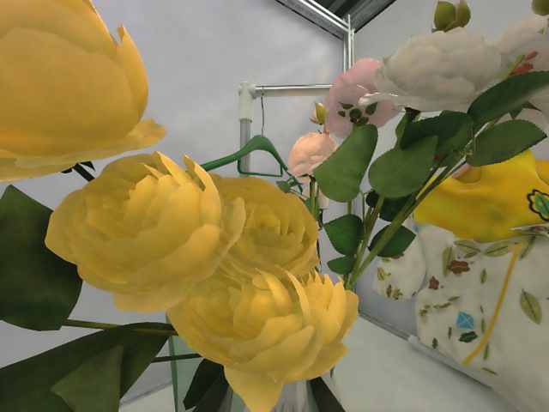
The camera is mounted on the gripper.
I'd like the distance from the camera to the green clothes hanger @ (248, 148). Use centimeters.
29.4cm
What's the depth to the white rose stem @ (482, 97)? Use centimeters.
10.3cm
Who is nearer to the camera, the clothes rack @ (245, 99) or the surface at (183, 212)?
the surface at (183, 212)
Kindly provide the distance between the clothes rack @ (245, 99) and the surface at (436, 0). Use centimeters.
59.6cm
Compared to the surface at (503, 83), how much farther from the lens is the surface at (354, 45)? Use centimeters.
61.4cm
